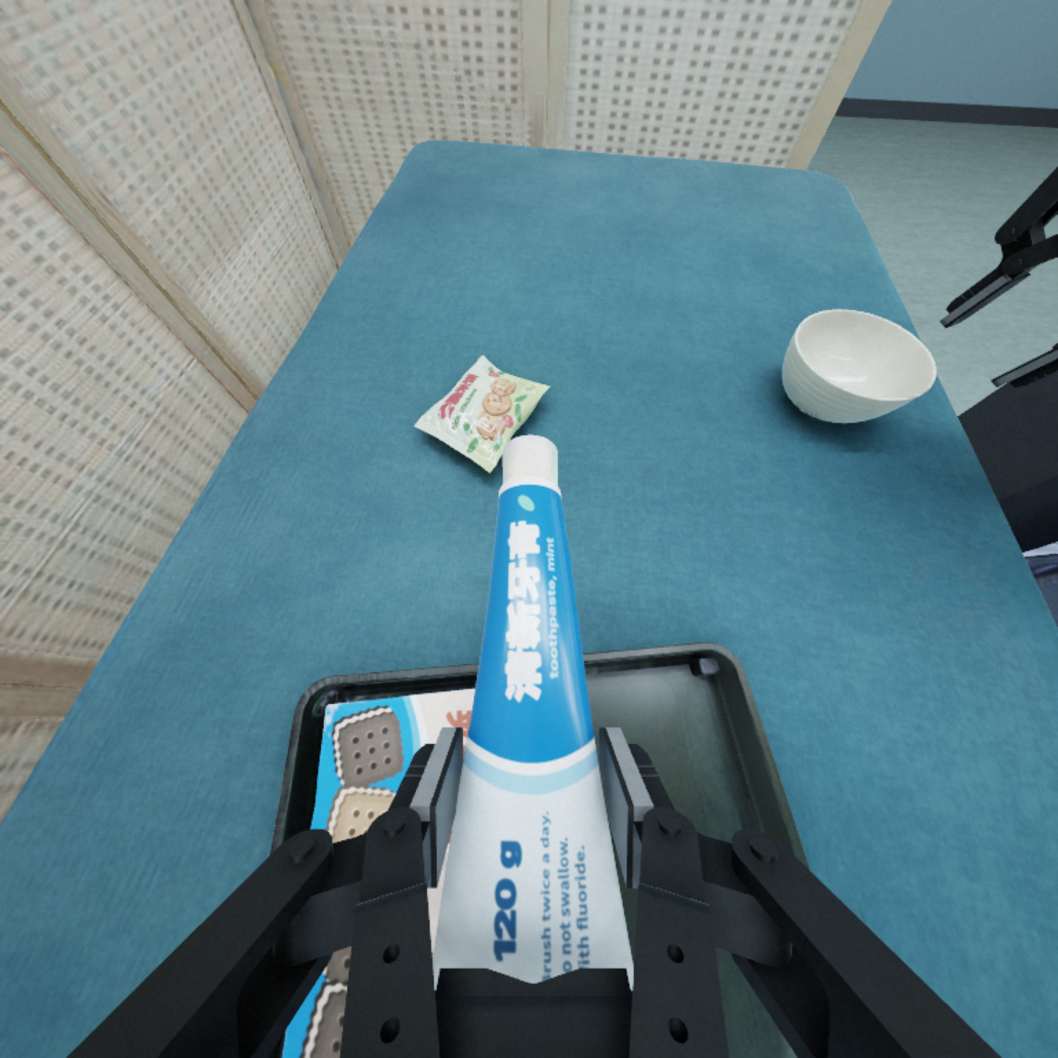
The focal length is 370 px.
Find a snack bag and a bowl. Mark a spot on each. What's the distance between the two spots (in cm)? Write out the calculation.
Snack bag: at (488, 402), depth ≈ 33.9 cm
Bowl: at (887, 369), depth ≈ 36.4 cm
Difference across the image ≈ 39.2 cm
Depth difference = 36.4 - 33.9 = 2.5 cm
Total distance = sqrt(difference across the image^2 + depth difference^2) = sqrt(39.2^2 + 2.5^2) = 39.3 cm
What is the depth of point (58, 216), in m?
0.403
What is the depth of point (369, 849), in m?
0.081
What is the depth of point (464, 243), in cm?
51.1
